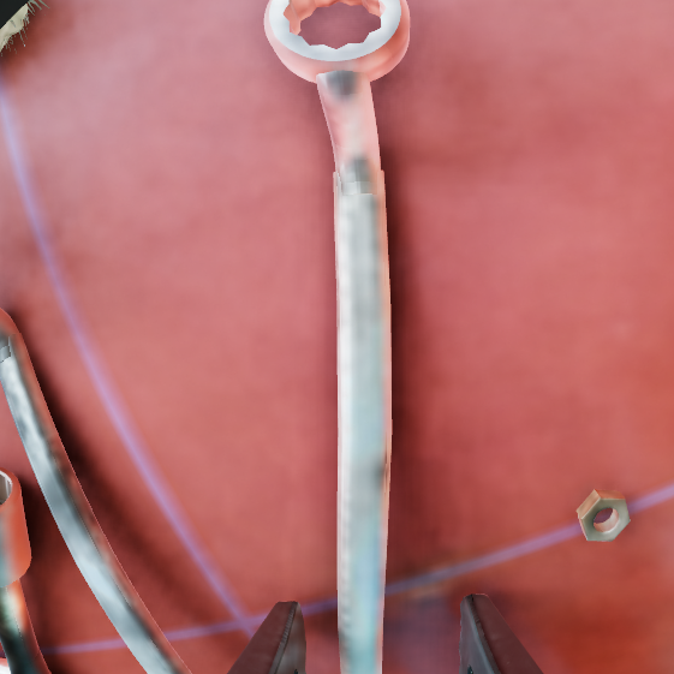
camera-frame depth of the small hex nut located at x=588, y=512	8.0 centimeters.
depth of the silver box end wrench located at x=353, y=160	6.8 centimeters.
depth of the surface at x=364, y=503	7.5 centimeters.
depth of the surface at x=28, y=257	8.3 centimeters.
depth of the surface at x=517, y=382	8.0 centimeters.
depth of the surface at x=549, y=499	8.4 centimeters.
